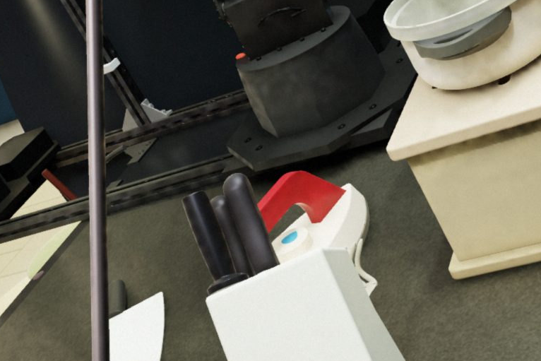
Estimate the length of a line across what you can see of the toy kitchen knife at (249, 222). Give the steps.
Physical span ≈ 1.5 cm
Opposite edges: (237, 227), (262, 217)
Span in the image = √((262 − 237)² + (227 − 217)²) = 27 px
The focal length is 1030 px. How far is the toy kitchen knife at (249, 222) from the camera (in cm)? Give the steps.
Distance = focal length × physical span / span in the image = 1030 × 1.5 / 27 = 57.2 cm
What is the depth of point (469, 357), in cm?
63.0
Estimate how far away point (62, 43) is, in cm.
131.8
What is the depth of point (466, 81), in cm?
66.7
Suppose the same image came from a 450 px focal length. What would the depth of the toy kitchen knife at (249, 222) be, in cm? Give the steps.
Distance = focal length × physical span / span in the image = 450 × 1.5 / 27 = 25.0 cm
